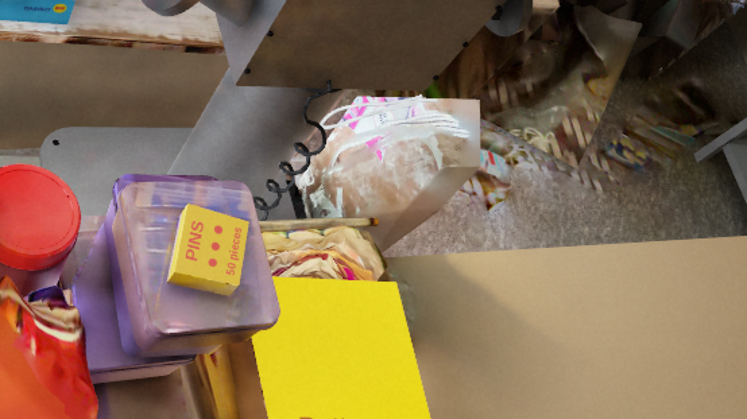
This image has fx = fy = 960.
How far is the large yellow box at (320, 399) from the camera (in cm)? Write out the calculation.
Actual size ≈ 22.0 cm
Opposite edges: (240, 415), (420, 380)
Size in pixels = √((420 - 240)² + (415 - 380)²) = 183 px
Depth = focal length · actual size / size in pixels = 960 · 22.0 / 183 = 115.4 cm
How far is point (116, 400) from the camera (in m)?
1.067
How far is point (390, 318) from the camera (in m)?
1.165
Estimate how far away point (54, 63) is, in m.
1.824
